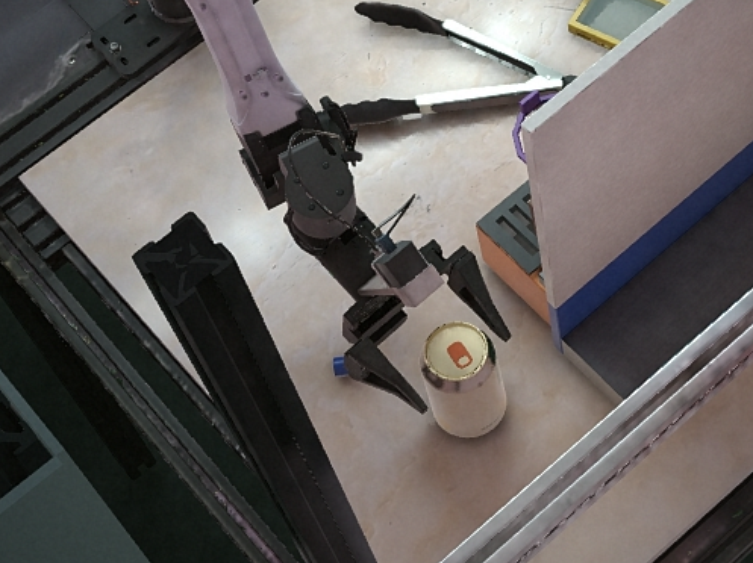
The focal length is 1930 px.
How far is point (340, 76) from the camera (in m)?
1.924
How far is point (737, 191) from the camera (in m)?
1.778
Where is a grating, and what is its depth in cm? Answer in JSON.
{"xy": [512, 205], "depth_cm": 174.4}
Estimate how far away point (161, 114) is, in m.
1.920
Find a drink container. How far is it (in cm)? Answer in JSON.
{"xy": [468, 365], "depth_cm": 162.3}
